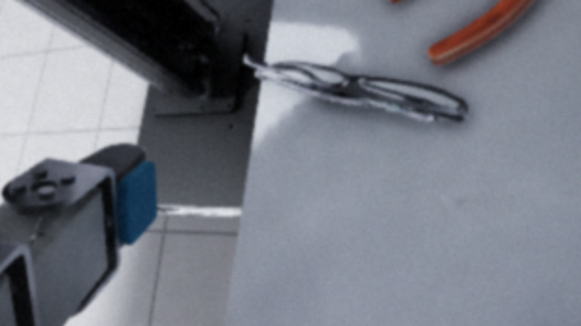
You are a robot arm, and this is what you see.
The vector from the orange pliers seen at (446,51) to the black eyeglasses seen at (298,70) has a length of 3 inches.
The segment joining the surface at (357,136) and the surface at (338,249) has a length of 3 inches.
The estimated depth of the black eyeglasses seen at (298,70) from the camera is 12 inches.
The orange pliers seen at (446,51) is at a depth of 12 inches.
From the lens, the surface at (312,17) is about 14 inches away.
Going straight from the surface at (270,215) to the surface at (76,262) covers 8 inches.
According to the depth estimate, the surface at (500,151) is 11 inches from the camera.
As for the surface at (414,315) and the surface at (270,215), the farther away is the surface at (270,215).
